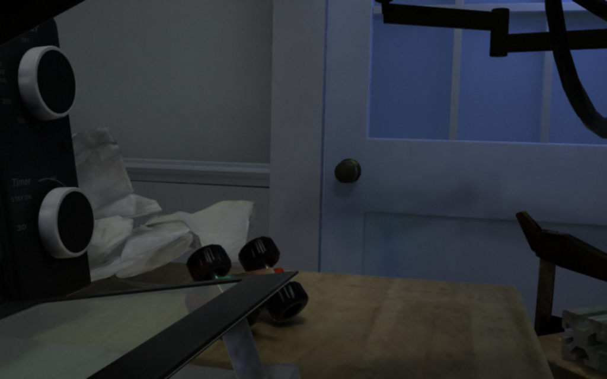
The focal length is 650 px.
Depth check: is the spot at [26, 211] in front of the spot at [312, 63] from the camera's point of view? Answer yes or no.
yes

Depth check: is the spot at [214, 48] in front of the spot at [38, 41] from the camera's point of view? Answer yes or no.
no

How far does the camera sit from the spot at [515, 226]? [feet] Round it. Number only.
5

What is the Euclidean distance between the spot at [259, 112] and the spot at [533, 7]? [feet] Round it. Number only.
2

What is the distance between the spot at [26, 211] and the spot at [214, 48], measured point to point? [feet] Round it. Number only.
4

